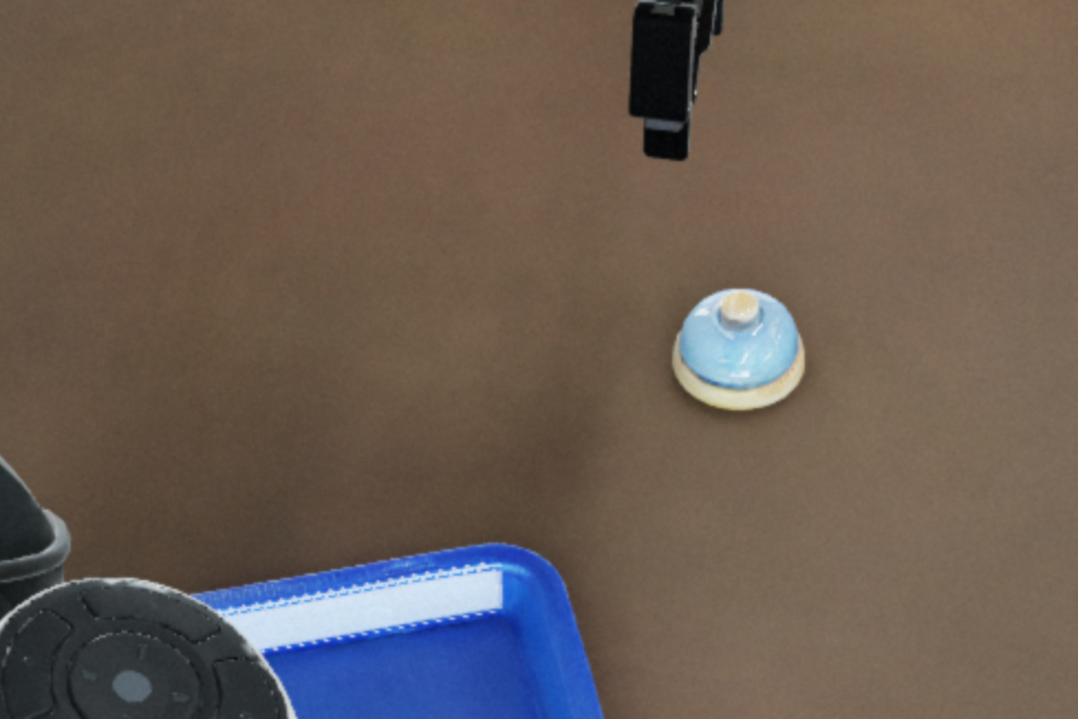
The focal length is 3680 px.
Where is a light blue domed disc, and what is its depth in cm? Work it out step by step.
Position in the image: (726, 349)
Edges: (675, 349), (804, 349)
Apparent size = 804 - 675 = 129 px
Actual size ~ 6.5 cm
Depth = focal length * actual size / apparent size = 3680 * 6.5 / 129 = 185.4 cm
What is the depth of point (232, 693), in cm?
85.0
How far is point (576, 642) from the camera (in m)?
1.722
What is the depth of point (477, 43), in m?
2.037
